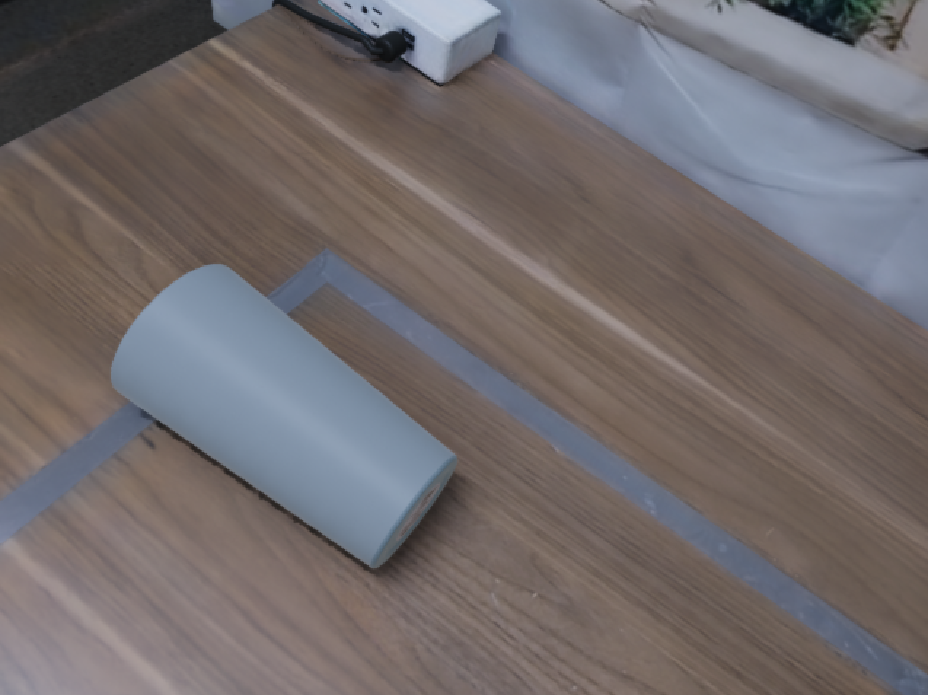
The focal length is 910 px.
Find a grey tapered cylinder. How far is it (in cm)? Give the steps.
Location: (345, 458)
Endpoints: (144, 309), (429, 508)
Size in pixels = sqrt((429 - 144)^2 + (508 - 309)^2) = 348 px
True size ≈ 17.8 cm
Depth = focal length * true size / size in pixels = 910 * 17.8 / 348 = 46.5 cm
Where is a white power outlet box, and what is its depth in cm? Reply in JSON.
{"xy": [437, 15], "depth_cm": 72.1}
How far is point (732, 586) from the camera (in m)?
0.540
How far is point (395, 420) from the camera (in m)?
0.475
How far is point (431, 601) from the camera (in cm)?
49.3
